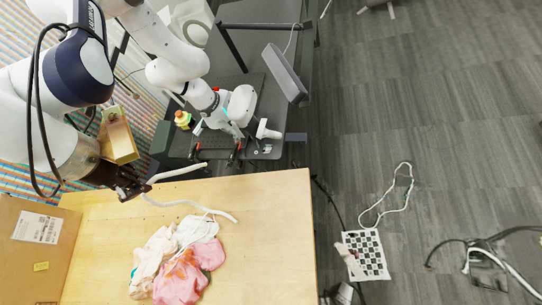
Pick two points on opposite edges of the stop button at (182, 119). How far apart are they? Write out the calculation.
Physical size ≈ 9.9 cm
Edges: (174, 118), (194, 122)
Size in pixels = sqrt((194 - 174)^2 + (122 - 118)^2) = 20 px
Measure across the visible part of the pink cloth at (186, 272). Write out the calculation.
Physical size ≈ 14.3 cm
Edges: (169, 261), (206, 286)
Size in pixels = sqrt((206 - 169)^2 + (286 - 261)^2) = 45 px
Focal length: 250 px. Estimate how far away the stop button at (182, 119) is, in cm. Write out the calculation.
Distance from the camera = focal length * physical size / size in pixels = 250 * 9.9 / 20 = 123.8 cm
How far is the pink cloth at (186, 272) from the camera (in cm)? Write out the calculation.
Distance from the camera = focal length * physical size / size in pixels = 250 * 14.3 / 45 = 79.4 cm
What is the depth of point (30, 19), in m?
1.364
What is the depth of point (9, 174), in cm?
122.4
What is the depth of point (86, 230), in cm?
107.5
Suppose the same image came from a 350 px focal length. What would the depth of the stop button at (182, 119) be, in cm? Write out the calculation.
Distance from the camera = focal length * physical size / size in pixels = 350 * 9.9 / 20 = 173.2 cm
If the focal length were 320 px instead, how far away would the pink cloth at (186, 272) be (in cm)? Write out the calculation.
Distance from the camera = focal length * physical size / size in pixels = 320 * 14.3 / 45 = 101.7 cm
